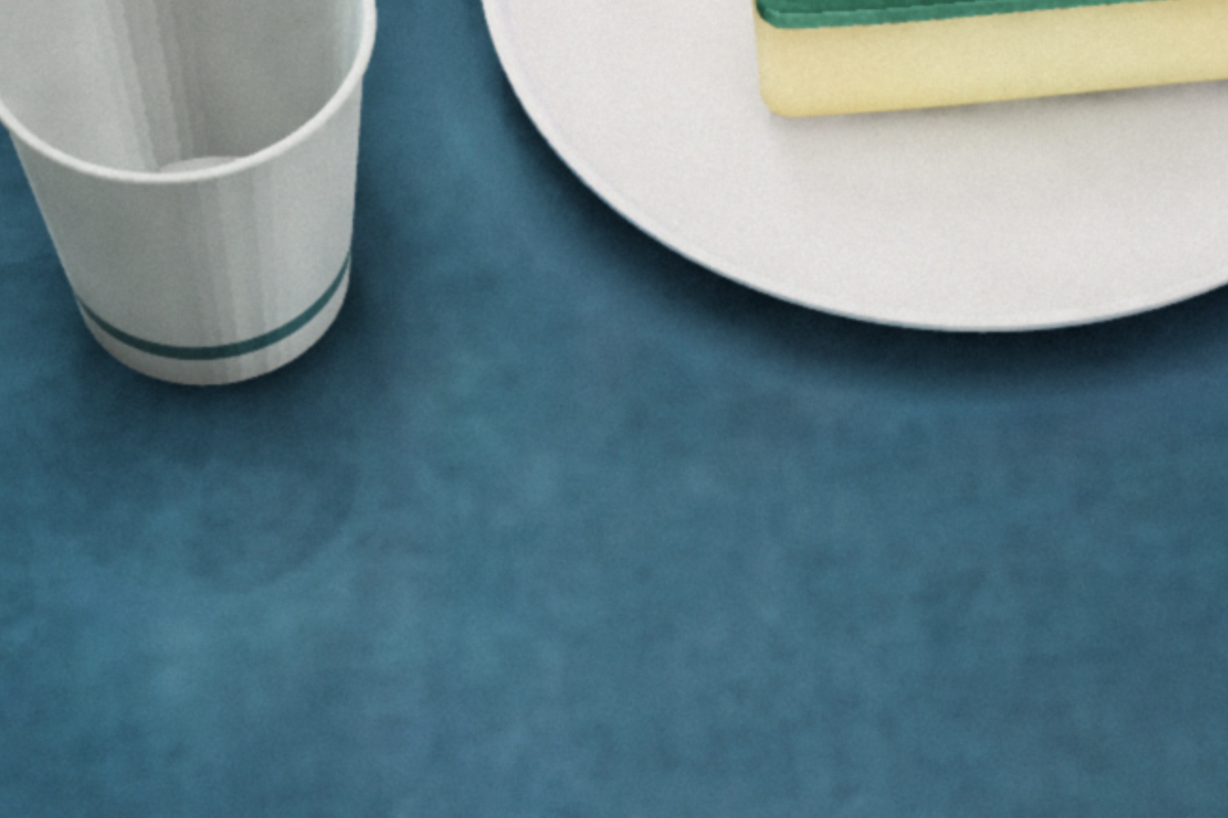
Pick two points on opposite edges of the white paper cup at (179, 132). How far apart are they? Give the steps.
True span ≈ 6.9 cm
Edge pixels: (35, 197), (373, 46)
Span in pixels = √((373 − 35)² + (197 − 46)²) = 370 px
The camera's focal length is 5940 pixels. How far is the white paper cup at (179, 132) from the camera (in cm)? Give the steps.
Distance from the camera = focal length × true span ÷ span in pixels = 5940 × 6.9 ÷ 370 = 110.8 cm
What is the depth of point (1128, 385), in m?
1.134
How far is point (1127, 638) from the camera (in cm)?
109.8
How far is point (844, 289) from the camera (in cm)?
113.1
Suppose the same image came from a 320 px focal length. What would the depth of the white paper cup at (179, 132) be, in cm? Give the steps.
Distance from the camera = focal length × true span ÷ span in pixels = 320 × 6.9 ÷ 370 = 6.0 cm
